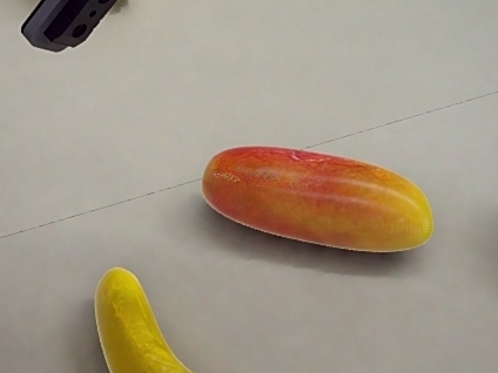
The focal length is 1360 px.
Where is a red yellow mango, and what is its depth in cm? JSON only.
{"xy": [270, 183], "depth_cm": 66.7}
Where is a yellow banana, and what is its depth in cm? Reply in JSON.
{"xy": [142, 354], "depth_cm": 58.5}
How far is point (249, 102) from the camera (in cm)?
78.7
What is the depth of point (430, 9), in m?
0.863
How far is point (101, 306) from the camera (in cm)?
62.1
